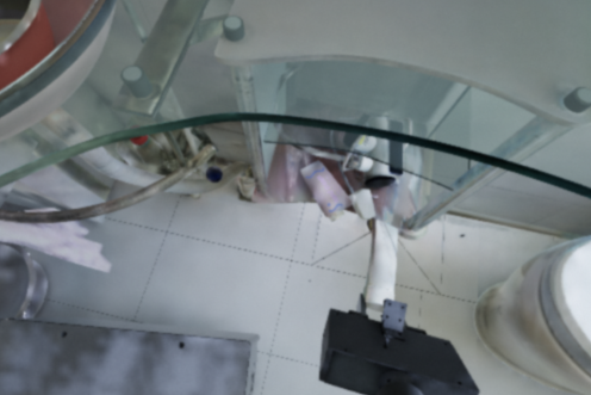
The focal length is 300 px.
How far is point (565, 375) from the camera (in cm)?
65.0
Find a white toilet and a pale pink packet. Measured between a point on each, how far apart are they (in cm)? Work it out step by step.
White toilet: at (540, 353), depth ≈ 65.7 cm
Pale pink packet: at (331, 189), depth ≈ 63.7 cm
Difference across the image ≈ 58.5 cm
Depth difference = 65.7 − 63.7 = 2.0 cm
Straight-line distance = √(difference across the image² + depth difference²) = √(58.5² + 2.0²) = 58.5 cm
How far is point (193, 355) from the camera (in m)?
0.624
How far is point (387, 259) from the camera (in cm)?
50.0
